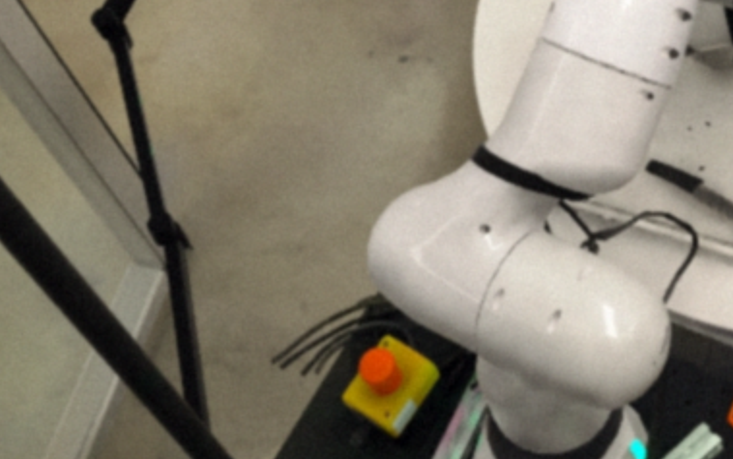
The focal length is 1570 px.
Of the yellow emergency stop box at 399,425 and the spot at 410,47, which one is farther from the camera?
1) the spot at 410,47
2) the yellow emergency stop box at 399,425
1
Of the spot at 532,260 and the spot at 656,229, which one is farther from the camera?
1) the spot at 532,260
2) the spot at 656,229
2
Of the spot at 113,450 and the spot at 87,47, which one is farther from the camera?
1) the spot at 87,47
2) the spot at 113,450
1
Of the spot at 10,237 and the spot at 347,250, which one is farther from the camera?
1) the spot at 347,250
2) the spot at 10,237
1
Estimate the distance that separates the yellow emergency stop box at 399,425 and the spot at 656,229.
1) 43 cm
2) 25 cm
1
